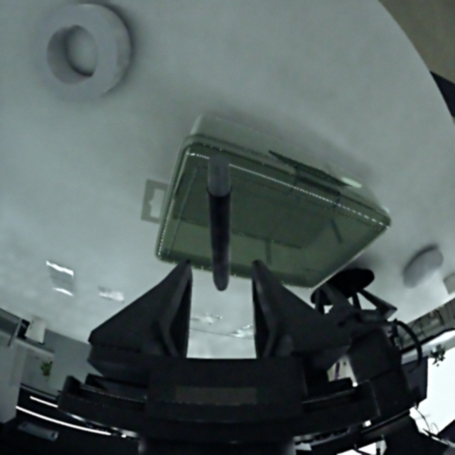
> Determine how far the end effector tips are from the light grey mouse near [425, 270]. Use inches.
The gap is 13.1 inches.
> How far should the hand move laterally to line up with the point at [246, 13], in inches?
Probably 0.6 inches right.
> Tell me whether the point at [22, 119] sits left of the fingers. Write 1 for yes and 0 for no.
1
